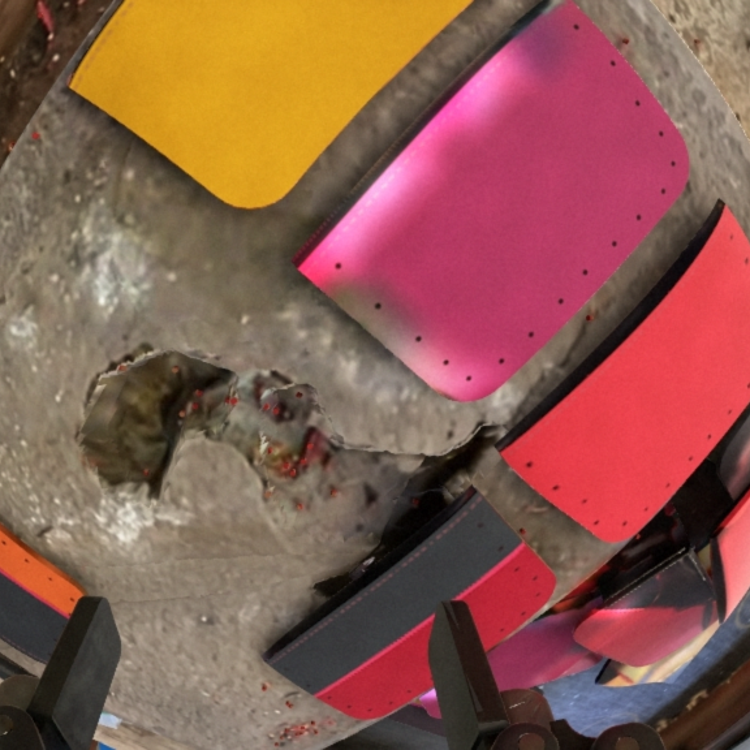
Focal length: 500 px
Before approaching the magenta leather panel at 525,125, the arm must first move 66 mm right and 121 mm up.
In the pointing direction, the distance still to close between the jaws and the magenta leather panel at 525,125 is 32 mm.
To line up on the red leather panel at 621,400, the camera view shows the gripper should go up.
Looking at the spot at pixel 171,419 and the spot at pixel 99,167, the one closer to the robot's fingers is the spot at pixel 171,419.
In the end effector's own frame, reaching the spot at pixel 340,275 takes a move of 18 mm right, 78 mm up and 33 mm forward.
